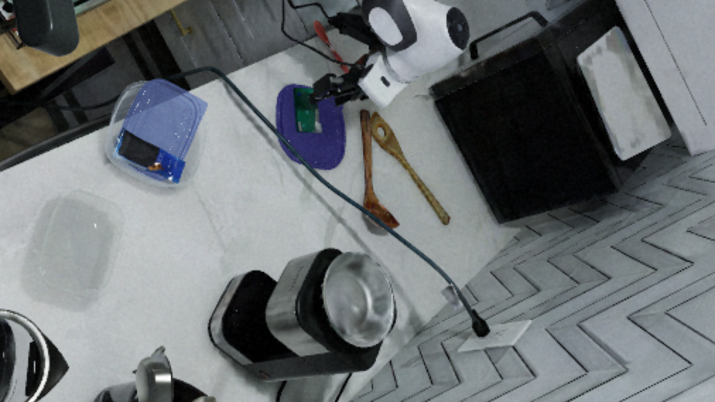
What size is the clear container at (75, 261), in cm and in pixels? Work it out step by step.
Physical size ≈ 15.5 cm
Edges: (69, 292), (98, 191)
Size in pixels = √((98 − 69)² + (292 − 191)²) = 105 px
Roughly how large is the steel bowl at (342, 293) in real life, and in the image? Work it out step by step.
Physical size ≈ 13.7 cm
Edges: (356, 251), (356, 346)
Size in pixels = 346 − 251 = 95 px
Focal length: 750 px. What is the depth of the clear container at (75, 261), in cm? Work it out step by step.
Distance from the camera = focal length × physical size ÷ size in pixels = 750 × 15.5 ÷ 105 = 110.7 cm
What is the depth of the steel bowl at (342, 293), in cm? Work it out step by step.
Distance from the camera = focal length × physical size ÷ size in pixels = 750 × 13.7 ÷ 95 = 108.2 cm
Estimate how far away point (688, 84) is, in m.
1.682
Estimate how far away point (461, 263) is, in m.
1.692
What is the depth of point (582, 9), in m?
1.690
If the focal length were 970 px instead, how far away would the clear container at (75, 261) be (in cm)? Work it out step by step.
Distance from the camera = focal length × physical size ÷ size in pixels = 970 × 15.5 ÷ 105 = 143.2 cm
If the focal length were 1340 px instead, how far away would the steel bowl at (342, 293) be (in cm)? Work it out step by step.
Distance from the camera = focal length × physical size ÷ size in pixels = 1340 × 13.7 ÷ 95 = 193.2 cm
